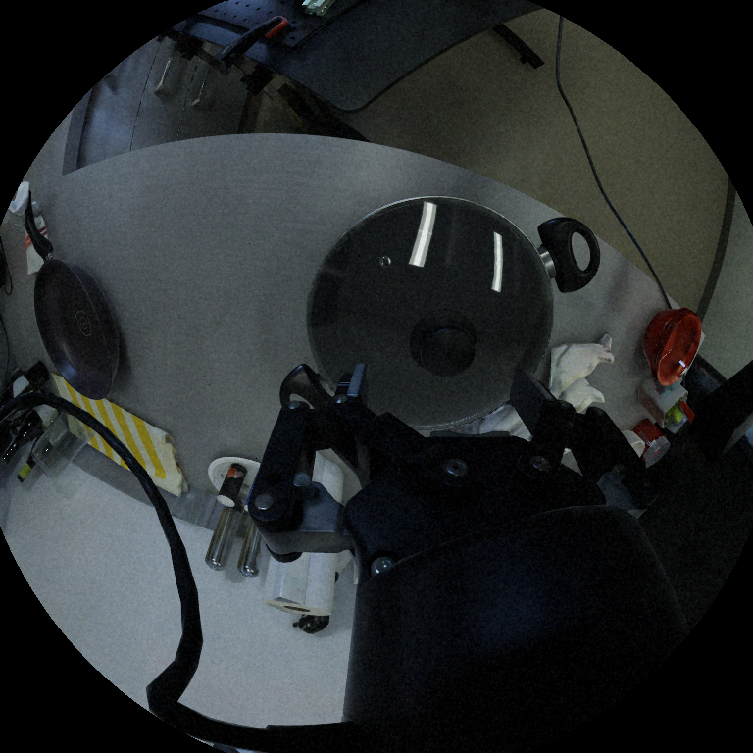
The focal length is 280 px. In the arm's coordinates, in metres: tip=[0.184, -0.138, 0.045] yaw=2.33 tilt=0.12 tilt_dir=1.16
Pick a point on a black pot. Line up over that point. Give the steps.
Black pot: pixel (558, 239)
Where the gripper would land: (424, 328)
Offset right in the picture ~ 0.131 m
Offset up in the picture ~ 0.088 m
Picture right, in the arm's axes = (cos(yaw), sin(yaw)) = (cos(2.33), sin(2.33)) = (-0.688, 0.725)
Picture up, in the arm's axes = (-sin(yaw), cos(yaw)) = (-0.725, -0.688)
Move = offset right * picture right + offset up * picture up = 0.131 * (-0.688, 0.725) + 0.088 * (-0.725, -0.688) = (-0.154, 0.034) m
Target = tip + move = (0.184, -0.138) + (-0.154, 0.034) = (0.030, -0.104) m
Distance to move = sqrt((-0.154)**2 + 0.034**2) = 0.158 m
Lined up to begin with (within 0.02 m)? 0.158 >= 0.02, so no
